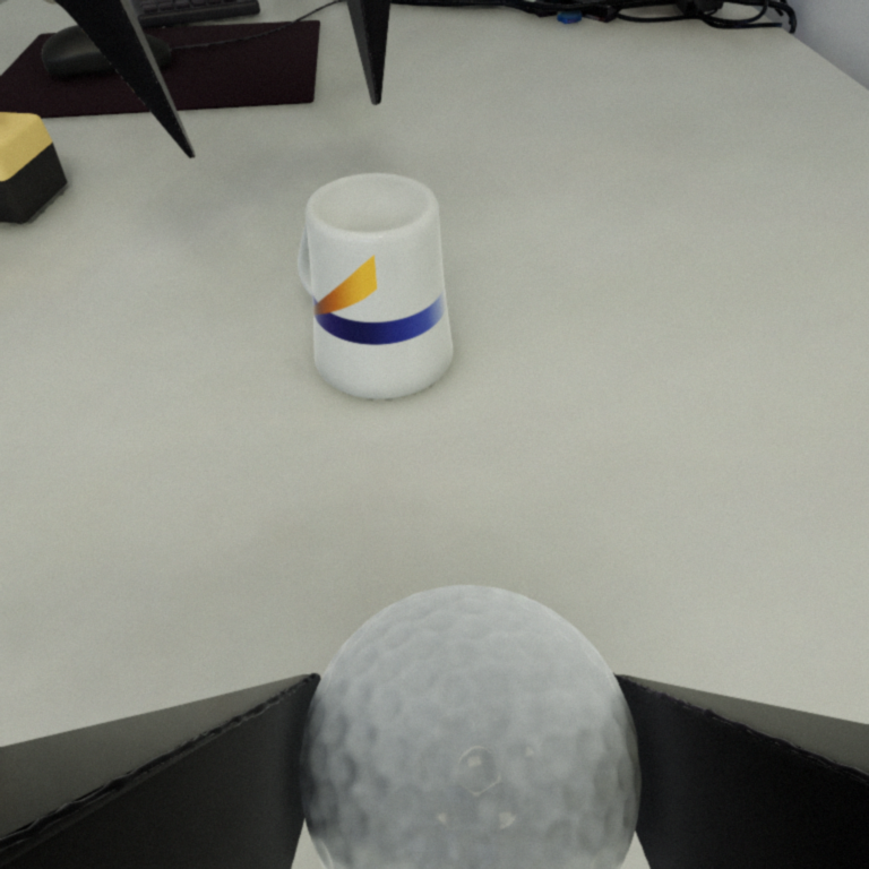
[request] Is the white cup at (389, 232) inside 120 mm of the manipulator's finger tips?
[reply] No
